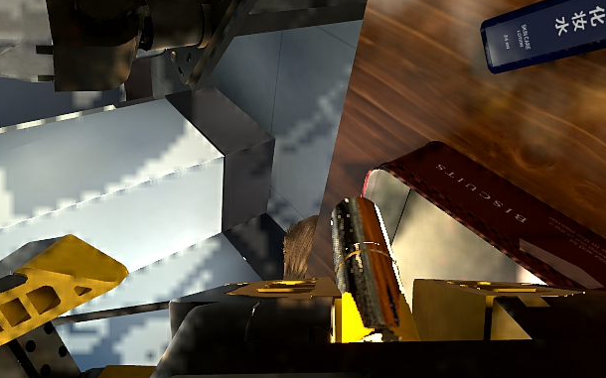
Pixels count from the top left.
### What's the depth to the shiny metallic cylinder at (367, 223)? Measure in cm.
Approximately 15.4 cm

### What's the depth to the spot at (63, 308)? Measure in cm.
Approximately 18.9 cm

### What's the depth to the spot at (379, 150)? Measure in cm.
Approximately 32.3 cm

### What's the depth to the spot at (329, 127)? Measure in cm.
Approximately 151.6 cm

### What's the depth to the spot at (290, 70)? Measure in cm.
Approximately 157.9 cm

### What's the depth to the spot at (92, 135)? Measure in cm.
Approximately 167.1 cm

